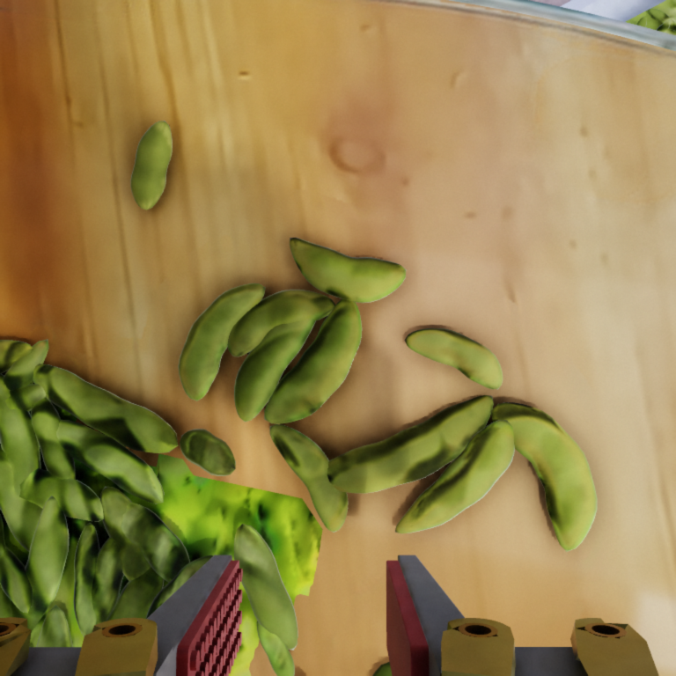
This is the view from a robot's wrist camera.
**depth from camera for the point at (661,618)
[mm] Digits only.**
207

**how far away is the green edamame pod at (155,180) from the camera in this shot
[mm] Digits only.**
234

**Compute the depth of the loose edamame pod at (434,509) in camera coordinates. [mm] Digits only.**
211

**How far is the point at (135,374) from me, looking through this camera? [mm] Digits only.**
238

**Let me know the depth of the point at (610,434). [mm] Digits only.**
213

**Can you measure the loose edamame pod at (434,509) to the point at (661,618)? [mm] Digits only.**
79

